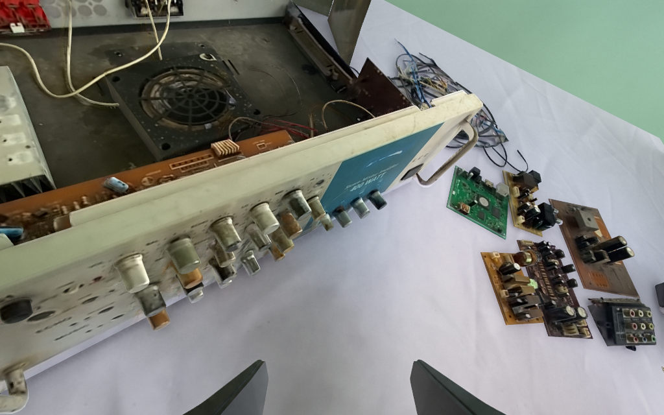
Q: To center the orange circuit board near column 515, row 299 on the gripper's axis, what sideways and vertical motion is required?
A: The sideways and vertical offset from the gripper's axis to the orange circuit board near column 515, row 299 is 22.4 cm right and 19.2 cm down.
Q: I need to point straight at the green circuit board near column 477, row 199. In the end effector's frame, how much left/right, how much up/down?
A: The alignment correction needed for the green circuit board near column 477, row 199 in the gripper's own frame is 21.9 cm right and 12.9 cm down.
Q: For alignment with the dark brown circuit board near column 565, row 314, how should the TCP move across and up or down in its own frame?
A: Aligning the claw with the dark brown circuit board near column 565, row 314 in the gripper's own frame takes 28.4 cm right and 20.5 cm down.
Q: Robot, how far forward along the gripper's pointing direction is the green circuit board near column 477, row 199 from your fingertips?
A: The remaining forward travel before the fingers are even with the green circuit board near column 477, row 199 is 34.9 cm.
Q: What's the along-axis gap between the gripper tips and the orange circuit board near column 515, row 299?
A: To be level with the orange circuit board near column 515, row 299, the gripper must still advance 20.9 cm.
